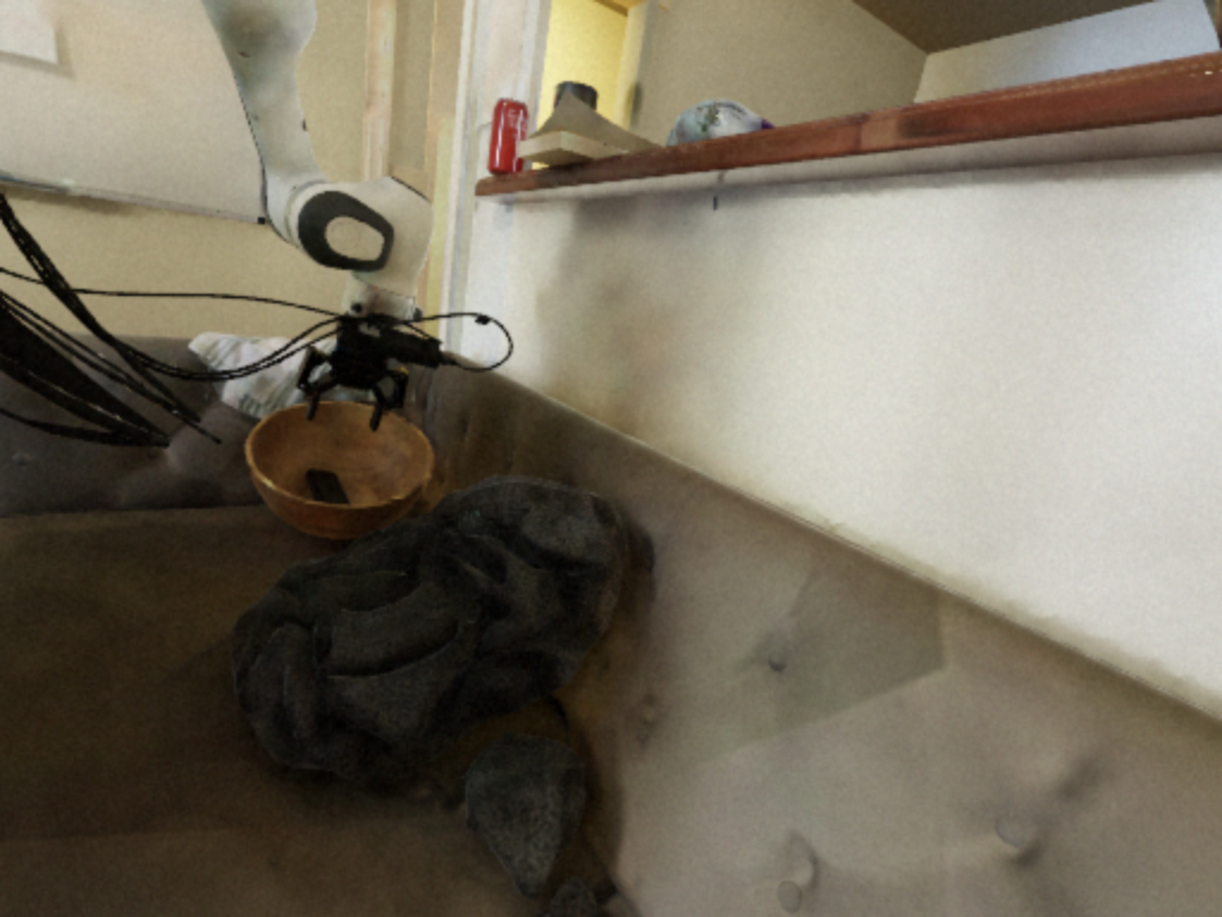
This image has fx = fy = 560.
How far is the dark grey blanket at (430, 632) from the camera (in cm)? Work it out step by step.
Actual size: about 35.4 cm
Edge pixels: (246, 714), (625, 547)
Apparent size = sqrt((625 - 246)^2 + (714 - 547)^2) = 414 px
Distance from the camera = focal length * actual size / apparent size = 560 * 35.4 / 414 = 47.9 cm
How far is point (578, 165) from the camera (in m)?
0.81
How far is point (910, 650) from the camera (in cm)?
36.7
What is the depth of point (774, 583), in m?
0.45
